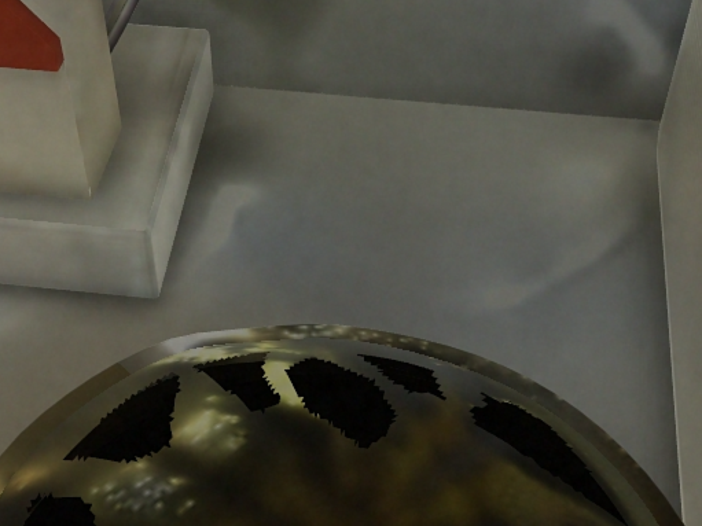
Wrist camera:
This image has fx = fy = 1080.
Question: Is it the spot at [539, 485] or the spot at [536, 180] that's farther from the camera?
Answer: The spot at [536, 180].

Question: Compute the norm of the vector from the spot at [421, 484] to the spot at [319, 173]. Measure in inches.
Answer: 6.4 inches.

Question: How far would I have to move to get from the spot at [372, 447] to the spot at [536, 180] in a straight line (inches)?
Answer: 6.5 inches.

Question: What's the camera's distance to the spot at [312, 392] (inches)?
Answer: 5.2 inches.

